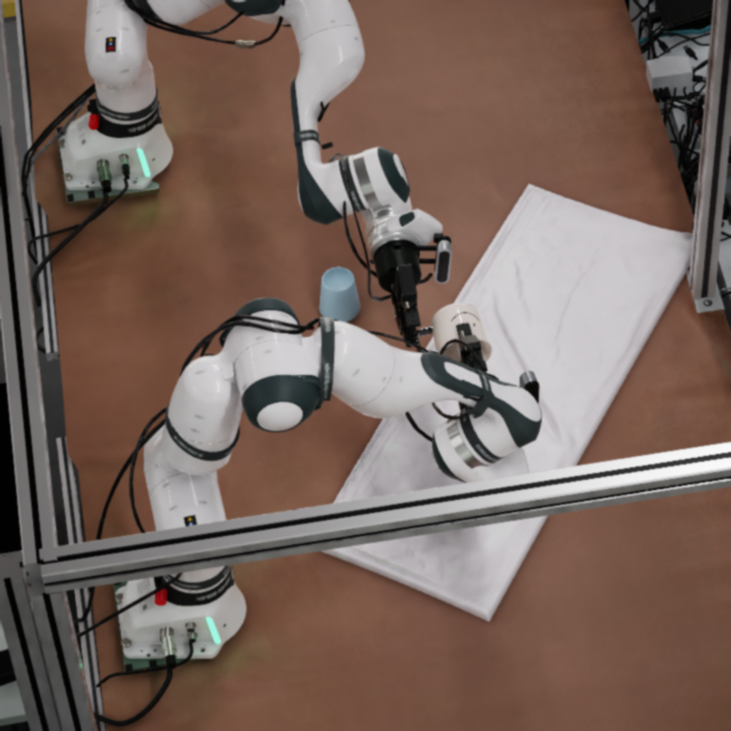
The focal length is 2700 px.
[request] What depth would a depth sensor at the camera report for the point at 342,722? Reply in plain English.
[reply] The point at 342,722 sits about 4.36 m away.
[request] Find the distance between the cup seen at 333,305 and the camera. Reply in plain English.
[reply] Close to 4.85 m.
[request] Give me the depth of the point at 371,632. Reply in plain English.
[reply] Its depth is about 4.47 m.
